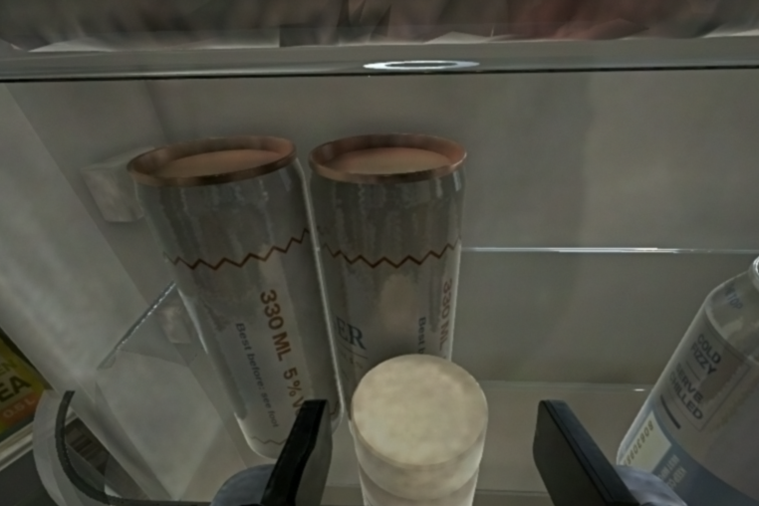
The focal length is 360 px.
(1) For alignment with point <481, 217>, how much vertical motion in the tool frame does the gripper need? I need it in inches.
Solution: 2.1 up
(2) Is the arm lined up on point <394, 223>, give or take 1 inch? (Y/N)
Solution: N
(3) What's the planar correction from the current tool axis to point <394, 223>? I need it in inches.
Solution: 0.4 left and 2.3 up
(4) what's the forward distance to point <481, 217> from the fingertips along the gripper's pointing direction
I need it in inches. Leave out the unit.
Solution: 3.4
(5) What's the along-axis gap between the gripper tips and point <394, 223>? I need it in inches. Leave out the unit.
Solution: 0.5
